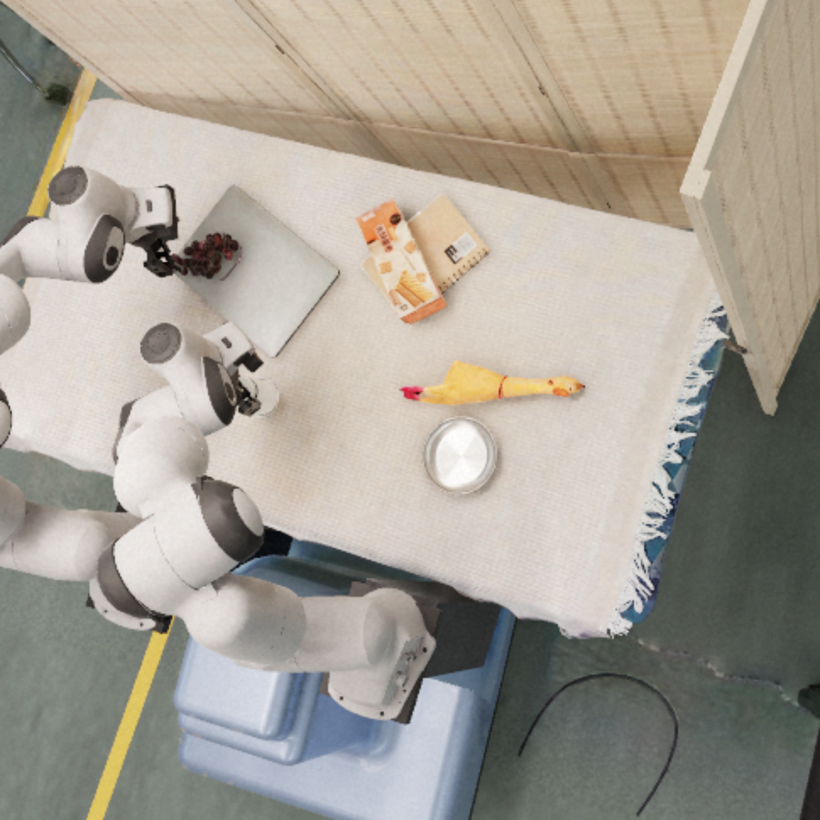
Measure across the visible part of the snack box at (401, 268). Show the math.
True size ≈ 22.3 cm
Opposite edges: (371, 208), (426, 316)
Apparent size = sqrt((426 - 371)^2 + (316 - 208)^2) = 121 px
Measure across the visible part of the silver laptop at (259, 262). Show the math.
True size ≈ 20.6 cm
Opposite edges: (219, 312), (288, 228)
Apparent size = sqrt((288 - 219)^2 + (312 - 228)^2) = 109 px
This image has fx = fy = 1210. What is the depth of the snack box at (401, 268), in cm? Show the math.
Distance from the camera = focal length * true size / apparent size = 1210 * 22.3 / 121 = 223.0 cm
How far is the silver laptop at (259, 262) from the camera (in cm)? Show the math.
Distance from the camera = focal length * true size / apparent size = 1210 * 20.6 / 109 = 228.7 cm
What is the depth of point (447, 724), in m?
2.523
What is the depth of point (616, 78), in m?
2.017
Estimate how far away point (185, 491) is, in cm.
151.7
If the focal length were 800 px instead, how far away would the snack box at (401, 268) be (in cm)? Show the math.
Distance from the camera = focal length * true size / apparent size = 800 * 22.3 / 121 = 147.4 cm
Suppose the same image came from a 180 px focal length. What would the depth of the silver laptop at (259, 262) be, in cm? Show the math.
Distance from the camera = focal length * true size / apparent size = 180 * 20.6 / 109 = 34.0 cm
